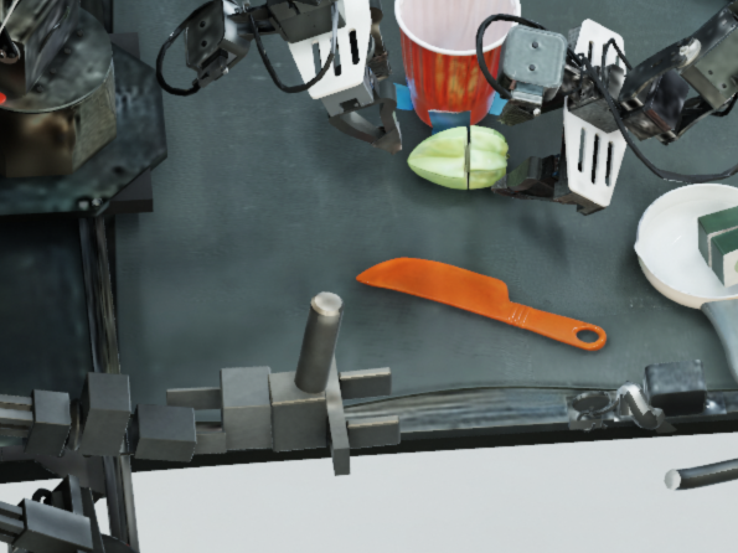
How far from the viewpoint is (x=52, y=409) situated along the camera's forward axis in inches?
158.31

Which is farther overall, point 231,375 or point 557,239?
point 557,239

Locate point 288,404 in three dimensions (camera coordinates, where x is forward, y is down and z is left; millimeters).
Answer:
(4037, 90, 57)

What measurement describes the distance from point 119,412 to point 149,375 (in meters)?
0.415

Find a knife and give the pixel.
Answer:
(450, 278)

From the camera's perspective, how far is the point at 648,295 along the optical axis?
4.489 m

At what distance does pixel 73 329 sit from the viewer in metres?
4.455

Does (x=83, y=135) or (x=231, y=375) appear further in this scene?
(x=83, y=135)

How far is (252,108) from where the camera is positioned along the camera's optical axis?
4.615 meters

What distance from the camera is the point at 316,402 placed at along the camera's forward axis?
4.039 m

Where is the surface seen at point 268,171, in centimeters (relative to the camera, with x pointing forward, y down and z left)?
(456.9, -8.3, 8.0)

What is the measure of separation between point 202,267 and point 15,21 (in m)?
0.244

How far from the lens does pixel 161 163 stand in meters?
4.573

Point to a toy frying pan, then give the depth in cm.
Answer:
[672,256], 451.3 cm

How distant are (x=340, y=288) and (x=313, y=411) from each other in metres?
0.452

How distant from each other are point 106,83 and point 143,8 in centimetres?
20.6

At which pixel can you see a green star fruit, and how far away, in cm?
(444, 146), 453.7 cm

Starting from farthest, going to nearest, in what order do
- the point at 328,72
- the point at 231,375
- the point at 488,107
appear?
the point at 488,107 > the point at 328,72 > the point at 231,375

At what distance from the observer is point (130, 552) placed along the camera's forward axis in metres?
4.191

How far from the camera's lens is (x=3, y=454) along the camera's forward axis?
14.321ft
